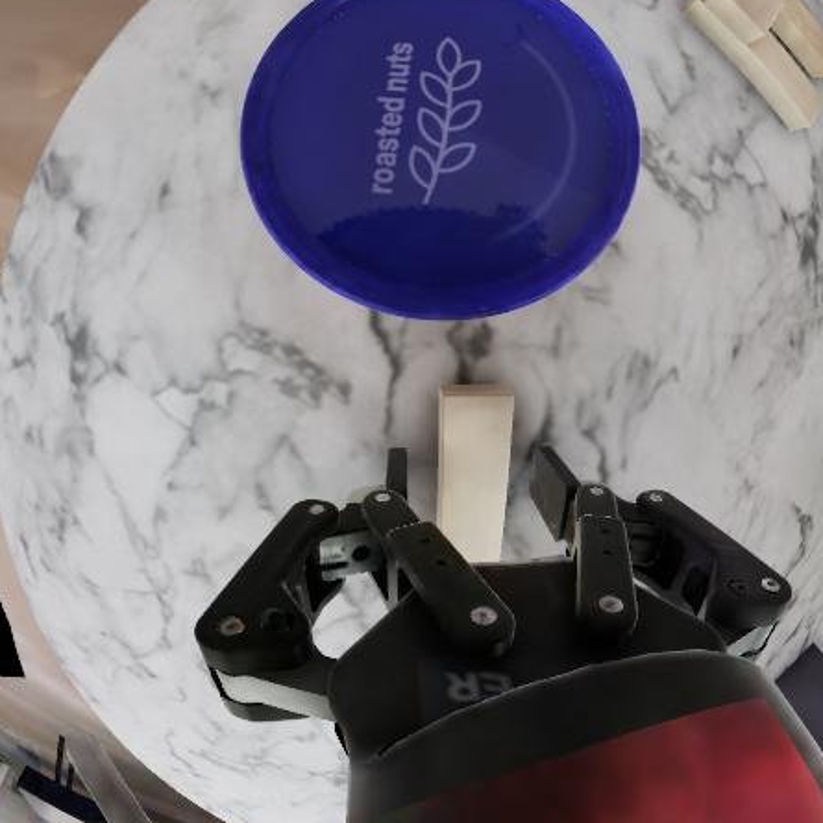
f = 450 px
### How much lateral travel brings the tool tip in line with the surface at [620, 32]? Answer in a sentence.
The lateral offset of the surface at [620, 32] from the gripper fingertips is 6.0 cm to the right.

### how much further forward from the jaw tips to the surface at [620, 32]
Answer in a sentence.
For the fingertips to be even with the surface at [620, 32], the arm must advance 0.5 cm.

